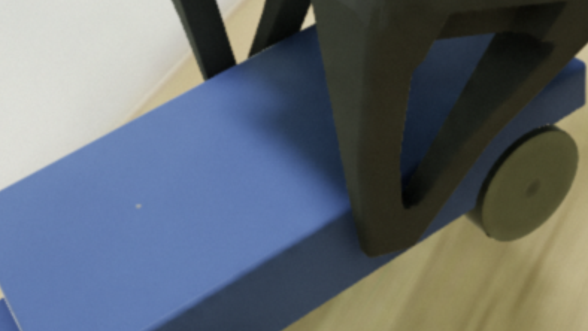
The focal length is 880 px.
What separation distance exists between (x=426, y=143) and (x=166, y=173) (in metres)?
0.065

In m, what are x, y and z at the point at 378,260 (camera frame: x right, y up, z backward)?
(0.021, -0.023, -0.213)

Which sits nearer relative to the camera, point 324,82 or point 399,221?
point 399,221

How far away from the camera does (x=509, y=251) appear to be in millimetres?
287

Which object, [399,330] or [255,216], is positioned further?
[399,330]

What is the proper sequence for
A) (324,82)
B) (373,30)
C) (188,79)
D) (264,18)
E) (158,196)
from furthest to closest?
(188,79) > (264,18) > (324,82) > (158,196) > (373,30)

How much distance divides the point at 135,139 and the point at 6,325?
0.059 metres

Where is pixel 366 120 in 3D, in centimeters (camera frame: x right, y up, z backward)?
(1.4, 0.9, -16.8)

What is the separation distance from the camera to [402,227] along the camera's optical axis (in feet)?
0.669

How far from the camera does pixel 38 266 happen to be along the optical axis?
206 mm

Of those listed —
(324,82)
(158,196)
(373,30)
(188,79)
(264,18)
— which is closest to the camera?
(373,30)

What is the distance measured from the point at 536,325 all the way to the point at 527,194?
55mm

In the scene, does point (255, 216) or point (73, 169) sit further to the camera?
point (73, 169)

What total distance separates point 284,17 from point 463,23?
3.71 inches

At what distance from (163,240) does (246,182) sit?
0.082 ft

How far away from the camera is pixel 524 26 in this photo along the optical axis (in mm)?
177

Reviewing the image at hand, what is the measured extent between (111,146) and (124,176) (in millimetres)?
15

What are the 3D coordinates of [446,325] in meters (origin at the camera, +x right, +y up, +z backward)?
(0.047, -0.050, -0.271)

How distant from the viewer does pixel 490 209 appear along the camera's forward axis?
225 millimetres

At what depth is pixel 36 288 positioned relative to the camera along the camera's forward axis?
0.657 feet

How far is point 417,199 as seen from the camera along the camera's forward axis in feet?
0.662

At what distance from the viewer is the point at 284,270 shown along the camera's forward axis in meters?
0.197

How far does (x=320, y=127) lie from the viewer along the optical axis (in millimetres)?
222
